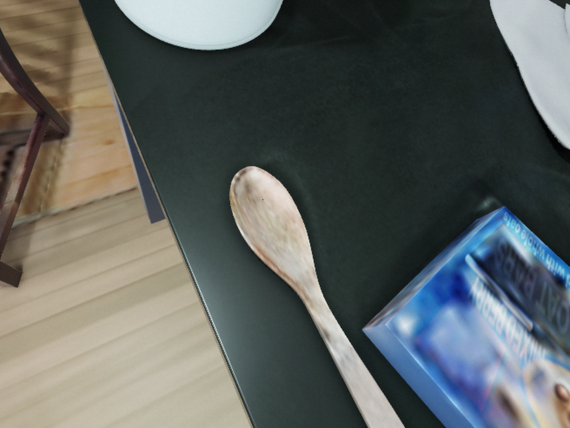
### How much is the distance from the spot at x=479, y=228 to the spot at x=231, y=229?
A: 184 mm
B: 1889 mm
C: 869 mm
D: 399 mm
A

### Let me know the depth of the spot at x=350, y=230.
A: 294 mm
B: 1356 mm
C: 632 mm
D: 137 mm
A

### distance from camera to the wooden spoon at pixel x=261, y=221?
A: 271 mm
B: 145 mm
A

